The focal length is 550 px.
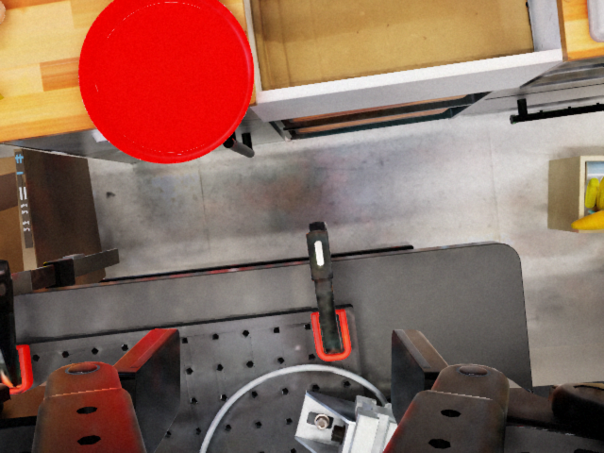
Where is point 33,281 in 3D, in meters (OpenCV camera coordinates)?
(-0.238, 0.049, 0.487)

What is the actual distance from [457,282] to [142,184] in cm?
87.6

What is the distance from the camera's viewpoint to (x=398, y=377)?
13.0 cm

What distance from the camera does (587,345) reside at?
113.1 centimetres

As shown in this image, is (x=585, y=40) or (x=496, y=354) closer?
(x=496, y=354)

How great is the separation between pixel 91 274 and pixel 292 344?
74.2cm

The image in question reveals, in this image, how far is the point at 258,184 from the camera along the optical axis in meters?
1.16

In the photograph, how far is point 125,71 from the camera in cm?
58.1

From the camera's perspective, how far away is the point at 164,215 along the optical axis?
1175mm

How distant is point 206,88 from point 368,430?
37.5cm

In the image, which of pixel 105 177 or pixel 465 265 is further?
pixel 105 177

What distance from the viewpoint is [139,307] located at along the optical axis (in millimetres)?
461

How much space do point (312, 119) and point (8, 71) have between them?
46.2 centimetres

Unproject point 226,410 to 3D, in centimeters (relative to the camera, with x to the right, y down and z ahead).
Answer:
(-6.1, 14.9, 44.5)

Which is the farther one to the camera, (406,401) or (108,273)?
(108,273)

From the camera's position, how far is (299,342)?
1.452 ft

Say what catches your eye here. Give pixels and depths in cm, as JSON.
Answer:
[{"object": "red plate", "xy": [176, 72], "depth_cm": 57.7}]

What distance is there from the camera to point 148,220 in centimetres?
117.7
